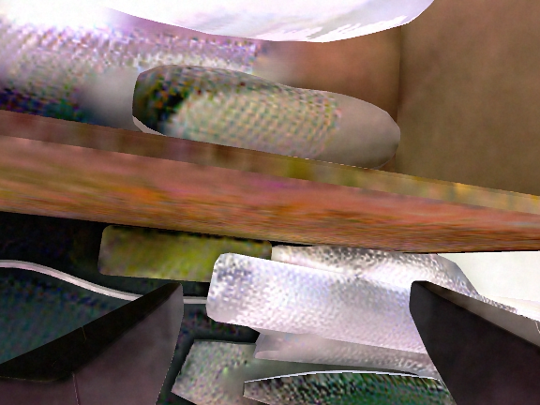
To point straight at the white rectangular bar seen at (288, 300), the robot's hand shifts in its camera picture down.
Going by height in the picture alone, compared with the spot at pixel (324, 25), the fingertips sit lower.
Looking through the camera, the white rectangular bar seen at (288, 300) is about 5 in away.
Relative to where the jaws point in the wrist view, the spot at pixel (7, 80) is 3 in up.
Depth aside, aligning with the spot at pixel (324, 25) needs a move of 1 in right and 4 in up.
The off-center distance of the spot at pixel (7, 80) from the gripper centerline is 4 in left.
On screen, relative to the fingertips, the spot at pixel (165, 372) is lower.
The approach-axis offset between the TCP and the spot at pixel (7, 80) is 2 in.
